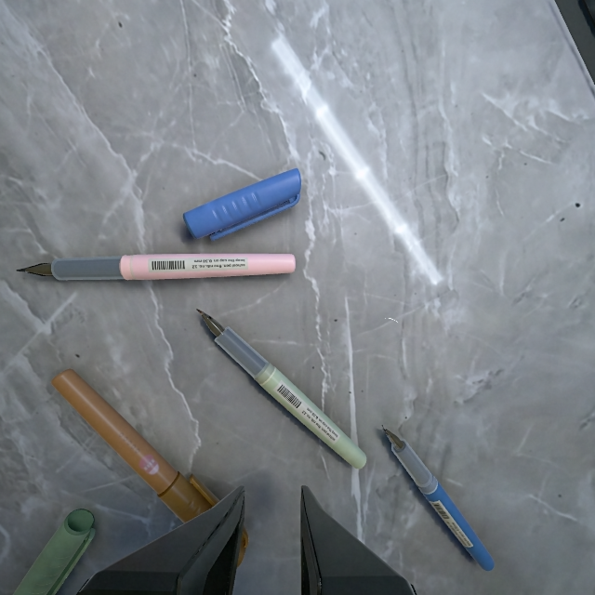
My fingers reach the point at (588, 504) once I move 21.7 cm right, 5.1 cm down and 7.0 cm forward.
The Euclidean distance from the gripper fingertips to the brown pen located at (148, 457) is 6.6 cm.
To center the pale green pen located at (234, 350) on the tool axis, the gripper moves 2.1 cm left and 6.9 cm up.
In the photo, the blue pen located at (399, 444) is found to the right of the gripper.
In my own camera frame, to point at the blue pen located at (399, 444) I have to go up.
